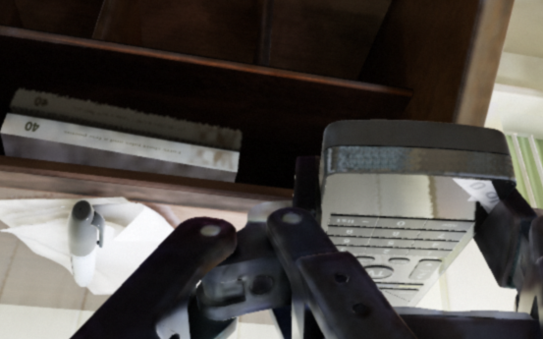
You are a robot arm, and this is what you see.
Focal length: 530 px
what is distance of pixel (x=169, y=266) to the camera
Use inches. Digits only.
4.2

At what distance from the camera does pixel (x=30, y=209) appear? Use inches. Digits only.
13.4

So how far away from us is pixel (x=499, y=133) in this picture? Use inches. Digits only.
5.3

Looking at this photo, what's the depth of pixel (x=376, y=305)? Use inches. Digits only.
3.5

